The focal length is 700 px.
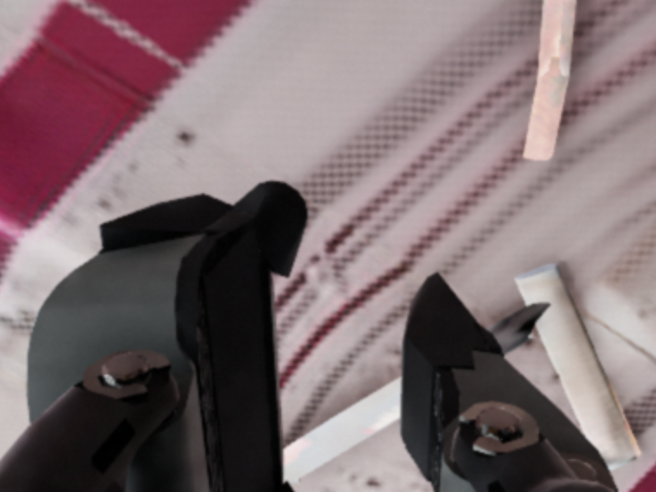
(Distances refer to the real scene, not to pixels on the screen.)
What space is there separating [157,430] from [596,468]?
0.165 feet

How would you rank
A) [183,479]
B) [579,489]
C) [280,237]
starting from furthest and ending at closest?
[280,237] → [183,479] → [579,489]

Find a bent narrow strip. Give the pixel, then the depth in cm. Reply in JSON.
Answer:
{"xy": [541, 132], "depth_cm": 15.1}

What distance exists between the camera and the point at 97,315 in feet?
0.28

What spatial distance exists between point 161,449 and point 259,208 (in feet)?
0.12

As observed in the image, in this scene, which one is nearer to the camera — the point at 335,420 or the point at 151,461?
the point at 151,461

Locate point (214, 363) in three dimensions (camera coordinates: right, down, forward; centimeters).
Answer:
(-1.5, 1.6, 9.4)

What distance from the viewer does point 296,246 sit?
109 millimetres

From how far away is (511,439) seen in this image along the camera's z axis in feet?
0.25

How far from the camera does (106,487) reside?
6.6 cm

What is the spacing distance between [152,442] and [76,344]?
0.057ft

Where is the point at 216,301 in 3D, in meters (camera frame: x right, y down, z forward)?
(-0.014, 0.007, 0.092)

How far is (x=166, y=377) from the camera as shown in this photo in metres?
0.08

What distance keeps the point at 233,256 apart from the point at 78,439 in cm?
3.5

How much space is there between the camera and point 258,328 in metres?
0.11

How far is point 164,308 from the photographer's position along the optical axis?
0.278ft

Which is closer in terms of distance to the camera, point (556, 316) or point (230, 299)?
point (230, 299)

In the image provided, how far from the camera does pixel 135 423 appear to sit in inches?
2.80
